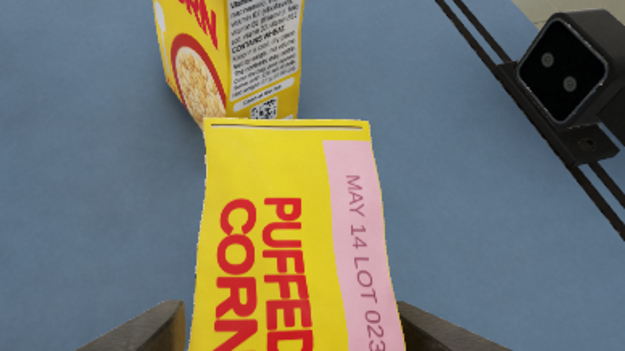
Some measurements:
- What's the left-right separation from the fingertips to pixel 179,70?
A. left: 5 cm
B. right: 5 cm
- A
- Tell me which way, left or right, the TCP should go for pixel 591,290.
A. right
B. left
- A
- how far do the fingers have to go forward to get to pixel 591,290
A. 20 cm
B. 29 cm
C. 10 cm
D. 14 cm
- C
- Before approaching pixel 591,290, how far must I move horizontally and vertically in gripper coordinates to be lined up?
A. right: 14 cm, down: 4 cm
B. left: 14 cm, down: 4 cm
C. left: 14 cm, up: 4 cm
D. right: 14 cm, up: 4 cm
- A
